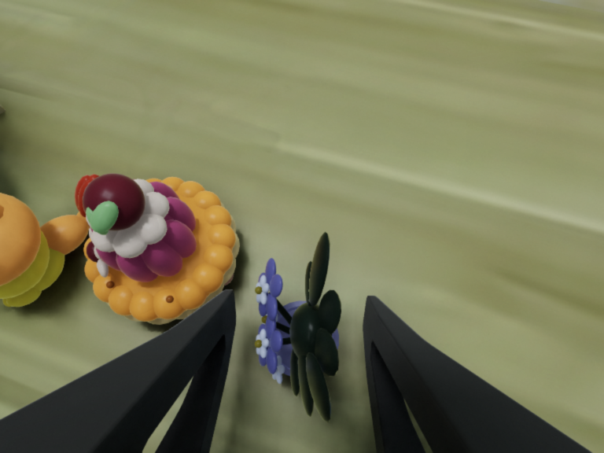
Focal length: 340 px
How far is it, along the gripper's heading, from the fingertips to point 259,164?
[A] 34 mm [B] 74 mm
B
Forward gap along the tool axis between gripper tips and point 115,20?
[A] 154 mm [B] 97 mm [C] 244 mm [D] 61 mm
A
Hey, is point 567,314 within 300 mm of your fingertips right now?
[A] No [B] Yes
B
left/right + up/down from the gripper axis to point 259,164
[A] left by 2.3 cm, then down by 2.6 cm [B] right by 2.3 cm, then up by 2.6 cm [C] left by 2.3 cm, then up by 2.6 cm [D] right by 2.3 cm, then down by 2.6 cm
C
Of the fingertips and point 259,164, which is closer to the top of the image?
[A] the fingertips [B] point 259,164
B
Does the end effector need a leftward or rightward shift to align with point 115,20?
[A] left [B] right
A
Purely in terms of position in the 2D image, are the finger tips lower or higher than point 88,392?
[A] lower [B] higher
B
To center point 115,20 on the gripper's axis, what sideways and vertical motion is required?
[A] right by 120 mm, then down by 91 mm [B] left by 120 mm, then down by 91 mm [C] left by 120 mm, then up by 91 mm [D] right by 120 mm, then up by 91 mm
C
